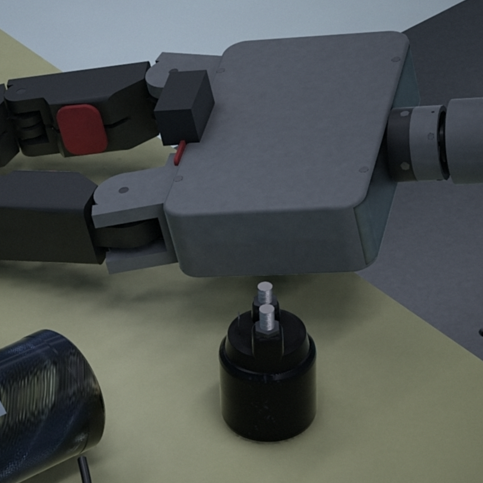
The length of the black solenoid located at <278, 409> is about 0.09 meters.
The real width of the black solenoid located at <278, 409> is roughly 0.05 meters.
